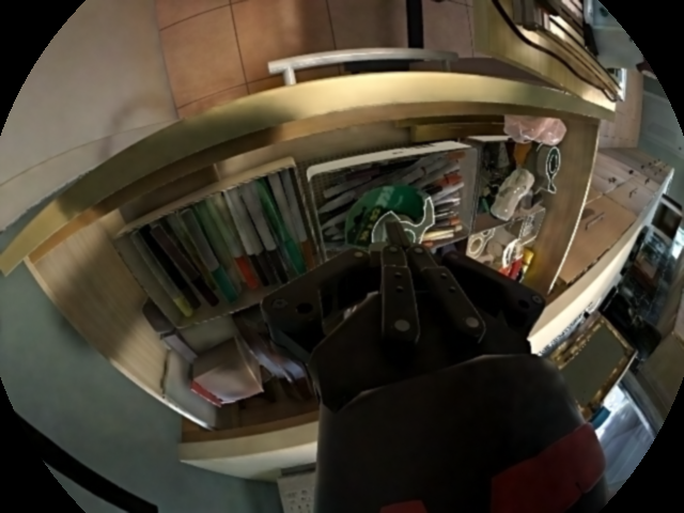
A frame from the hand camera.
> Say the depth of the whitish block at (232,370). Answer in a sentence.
From where the picture was taken, the whitish block at (232,370) is about 329 mm away.
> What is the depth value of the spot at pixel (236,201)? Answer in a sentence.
Relative to the camera, the spot at pixel (236,201) sits at a depth of 239 mm.
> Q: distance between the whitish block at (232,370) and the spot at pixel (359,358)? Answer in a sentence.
The whitish block at (232,370) and the spot at pixel (359,358) are 341 mm apart.
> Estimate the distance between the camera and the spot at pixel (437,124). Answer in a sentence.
The spot at pixel (437,124) sits 277 mm from the camera.
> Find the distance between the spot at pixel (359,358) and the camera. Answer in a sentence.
The spot at pixel (359,358) is at a depth of 71 mm.
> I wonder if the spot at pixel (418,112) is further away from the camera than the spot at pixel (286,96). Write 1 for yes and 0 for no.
1
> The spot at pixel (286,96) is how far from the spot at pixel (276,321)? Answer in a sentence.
The straight-line distance between the spot at pixel (276,321) and the spot at pixel (286,96) is 106 mm.
